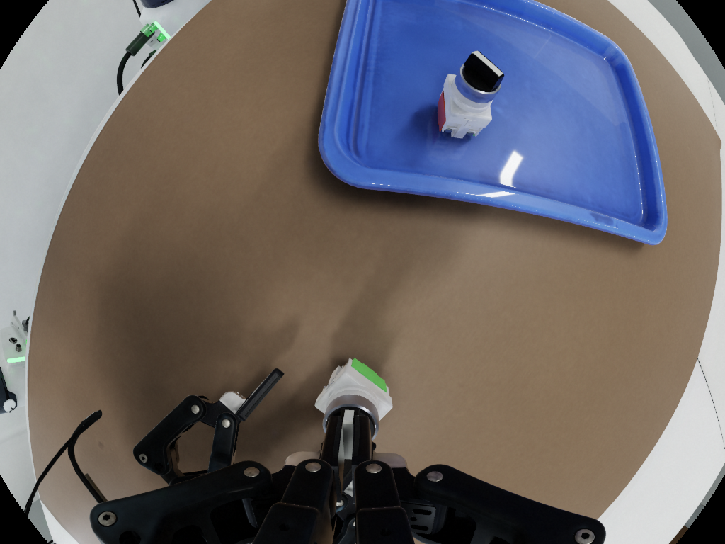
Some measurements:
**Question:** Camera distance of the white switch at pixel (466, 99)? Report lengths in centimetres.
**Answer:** 14.5 cm

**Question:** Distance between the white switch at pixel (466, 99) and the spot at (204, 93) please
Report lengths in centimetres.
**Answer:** 22.2 cm

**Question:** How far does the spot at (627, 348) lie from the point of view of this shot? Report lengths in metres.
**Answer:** 0.192 m

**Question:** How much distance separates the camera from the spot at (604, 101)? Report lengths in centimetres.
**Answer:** 19.0 cm

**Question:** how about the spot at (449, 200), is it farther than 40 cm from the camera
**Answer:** No

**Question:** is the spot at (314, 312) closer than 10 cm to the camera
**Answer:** No

